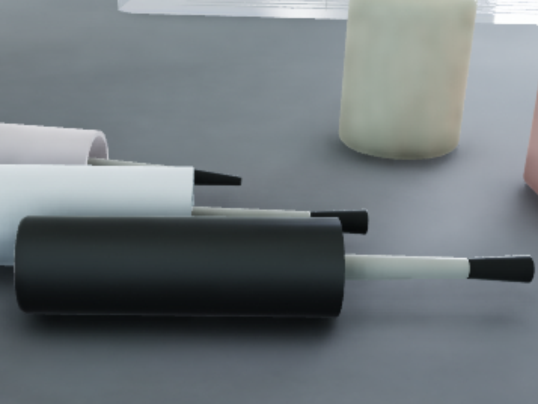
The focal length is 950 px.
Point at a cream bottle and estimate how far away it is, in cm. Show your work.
Pixel: (389, 119)
Edges: (346, 37), (471, 51)
Span in pixels = √((471 − 346)² + (51 − 37)²) = 126 px
True span ≈ 2.8 cm
Depth = focal length × true span ÷ span in pixels = 950 × 2.8 ÷ 126 = 21.1 cm
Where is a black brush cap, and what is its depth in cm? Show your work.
Pixel: (198, 258)
Edges: (13, 264), (534, 269)
Span in pixels = √((534 − 13)² + (269 − 264)²) = 521 px
True span ≈ 8.3 cm
Depth = focal length × true span ÷ span in pixels = 950 × 8.3 ÷ 521 = 15.1 cm
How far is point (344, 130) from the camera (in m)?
0.23
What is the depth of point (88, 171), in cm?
16.8
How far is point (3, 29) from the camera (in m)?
0.37
